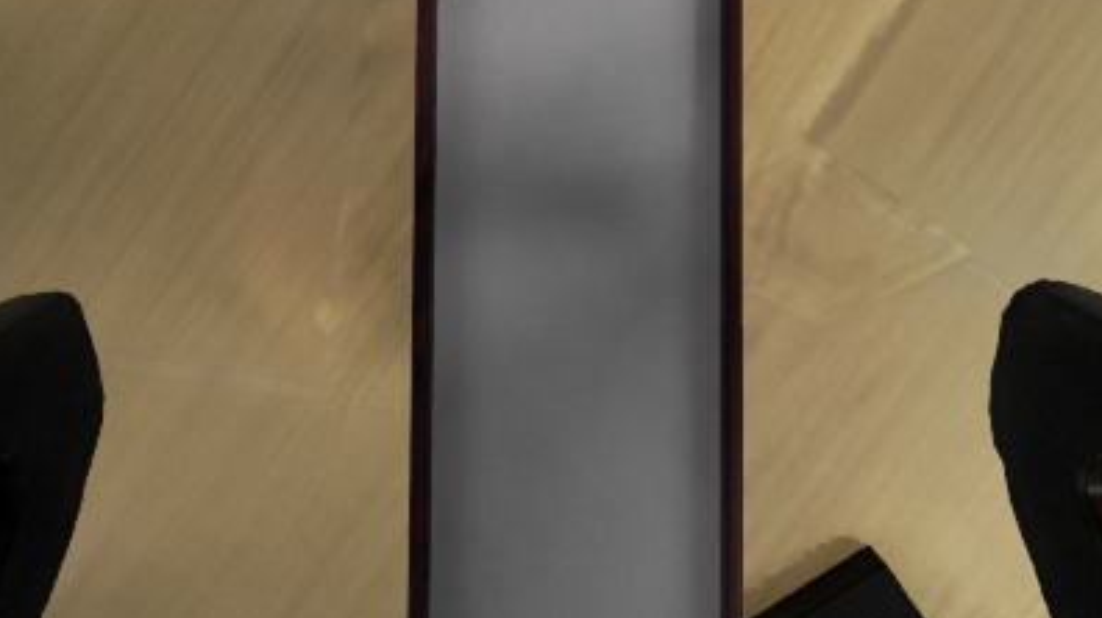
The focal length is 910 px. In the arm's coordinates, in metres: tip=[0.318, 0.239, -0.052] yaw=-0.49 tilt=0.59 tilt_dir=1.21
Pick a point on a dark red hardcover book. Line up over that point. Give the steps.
Dark red hardcover book: pixel (513, 555)
Spot straight below the gripper: (555, 304)
Offset right in the image: about -0.005 m
Offset up in the image: about -0.032 m
Image right, in the arm's axes = (cos(yaw), sin(yaw)) = (cos(-0.49), sin(-0.49)) = (0.882, -0.471)
Image up, in the arm's axes = (-sin(yaw), cos(yaw)) = (0.471, 0.882)
Move = offset right * image right + offset up * image up = -0.005 * (0.882, -0.471) + (-0.032) * (0.471, 0.882) = (-0.019, -0.026) m
New position = tip + move = (0.318, 0.239) + (-0.019, -0.026) = (0.299, 0.213) m
Distance to move = sqrt((-0.019)^2 + (-0.026)^2) = 0.032 m
Lined up before the move (within 0.02 m)? 0.032 >= 0.02, so no
